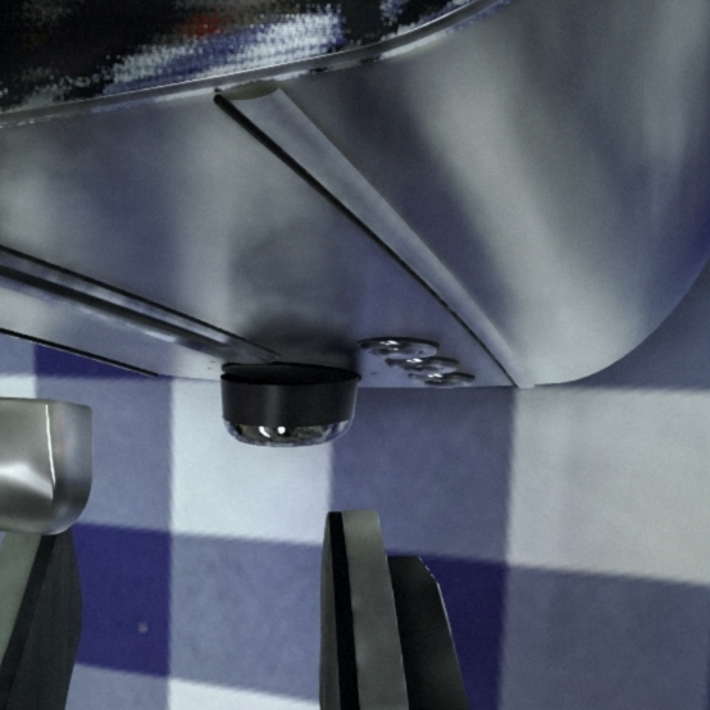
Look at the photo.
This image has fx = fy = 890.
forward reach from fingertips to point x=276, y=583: 73 mm.
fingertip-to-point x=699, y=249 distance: 86 mm.
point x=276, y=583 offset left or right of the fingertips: 14 mm right.
